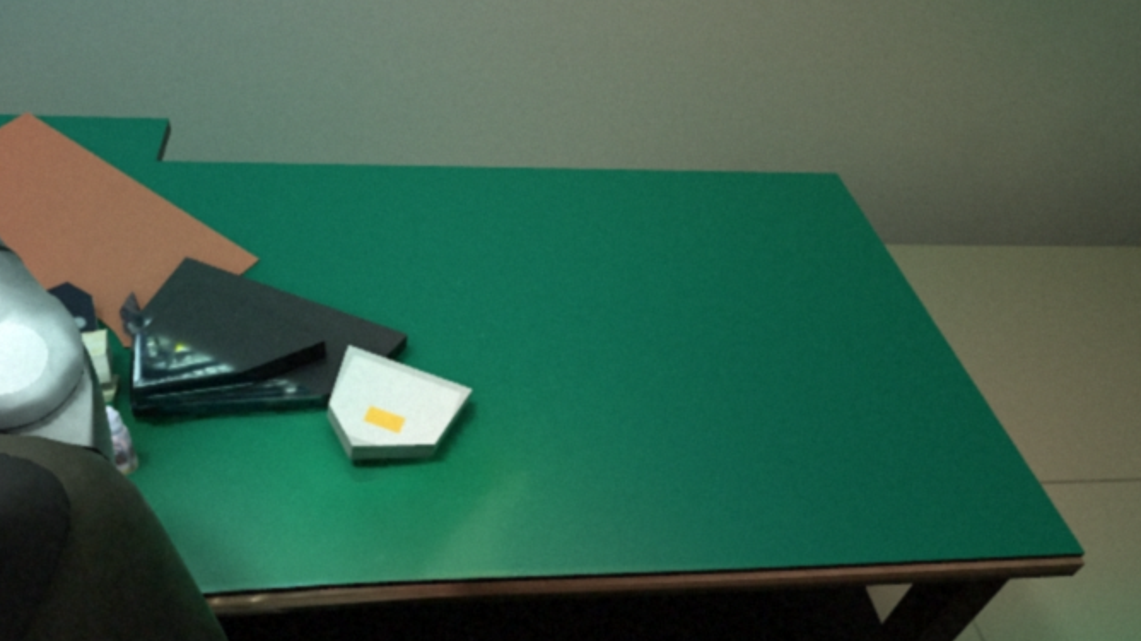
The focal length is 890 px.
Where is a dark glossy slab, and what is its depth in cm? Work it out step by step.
Pixel: (214, 342)
Edge pixels: (135, 353), (290, 324)
Size in pixels = √((290 − 135)² + (353 − 324)²) = 158 px
True size ≈ 14.0 cm
Depth = focal length × true size ÷ size in pixels = 890 × 14.0 ÷ 158 = 78.9 cm
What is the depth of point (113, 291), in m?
0.931
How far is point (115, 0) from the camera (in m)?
1.761
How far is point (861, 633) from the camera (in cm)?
156.2
